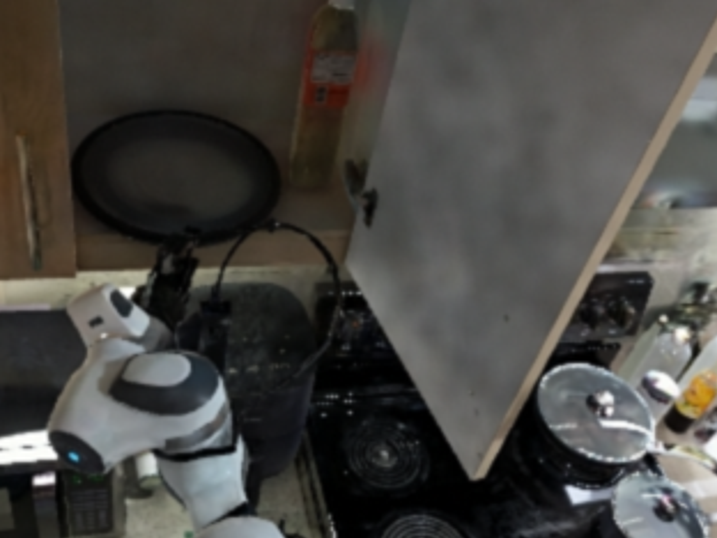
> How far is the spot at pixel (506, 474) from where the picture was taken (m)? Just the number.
1.65
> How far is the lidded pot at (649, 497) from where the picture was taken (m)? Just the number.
1.53
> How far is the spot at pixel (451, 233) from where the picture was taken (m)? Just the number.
0.94
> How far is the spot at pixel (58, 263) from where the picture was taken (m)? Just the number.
1.08
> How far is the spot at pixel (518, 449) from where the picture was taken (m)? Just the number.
1.71
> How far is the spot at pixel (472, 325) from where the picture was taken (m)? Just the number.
0.93
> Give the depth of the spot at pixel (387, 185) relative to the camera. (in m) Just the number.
1.07
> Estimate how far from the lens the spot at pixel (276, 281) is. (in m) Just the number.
1.63
